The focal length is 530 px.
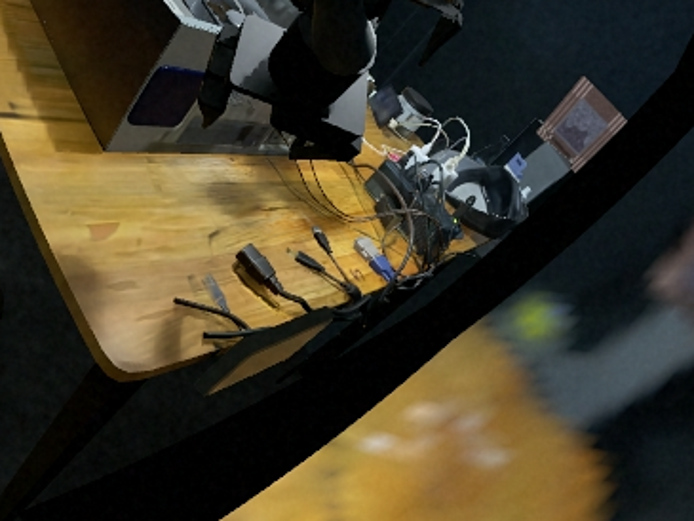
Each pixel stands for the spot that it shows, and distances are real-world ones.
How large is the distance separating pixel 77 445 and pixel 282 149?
534 millimetres

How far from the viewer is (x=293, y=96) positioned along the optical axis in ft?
1.07

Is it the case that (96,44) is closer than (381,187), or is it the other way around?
(96,44)

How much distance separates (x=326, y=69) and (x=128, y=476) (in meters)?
0.53

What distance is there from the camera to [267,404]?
2.660ft

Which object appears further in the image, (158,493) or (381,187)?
(381,187)

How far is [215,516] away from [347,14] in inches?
24.33

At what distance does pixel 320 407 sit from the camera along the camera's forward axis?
0.89 metres

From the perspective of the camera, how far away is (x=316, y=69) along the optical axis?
301mm

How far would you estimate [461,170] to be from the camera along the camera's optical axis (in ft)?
4.10

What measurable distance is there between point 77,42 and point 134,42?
0.404ft

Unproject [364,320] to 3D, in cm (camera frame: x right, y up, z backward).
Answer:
(2.5, -8.6, -75.3)

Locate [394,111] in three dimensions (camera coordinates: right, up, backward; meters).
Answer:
(0.122, 0.366, -1.262)

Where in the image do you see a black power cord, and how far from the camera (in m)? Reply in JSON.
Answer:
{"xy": [251, 259], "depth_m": 0.550}

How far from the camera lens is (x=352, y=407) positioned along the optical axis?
943mm

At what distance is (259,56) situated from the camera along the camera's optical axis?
0.33 m

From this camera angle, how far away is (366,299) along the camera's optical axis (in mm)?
679

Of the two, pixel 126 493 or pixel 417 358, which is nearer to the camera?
pixel 126 493
